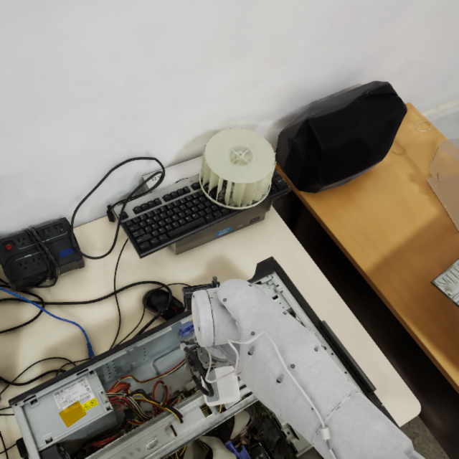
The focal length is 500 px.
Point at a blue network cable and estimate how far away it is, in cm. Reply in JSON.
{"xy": [92, 355], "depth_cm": 117.4}
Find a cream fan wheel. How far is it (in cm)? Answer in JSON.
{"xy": [224, 150], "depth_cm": 126.8}
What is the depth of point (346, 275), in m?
1.678
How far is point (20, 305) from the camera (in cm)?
124.0
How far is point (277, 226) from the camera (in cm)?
144.7
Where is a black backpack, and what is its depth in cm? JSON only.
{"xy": [354, 146], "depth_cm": 137.3}
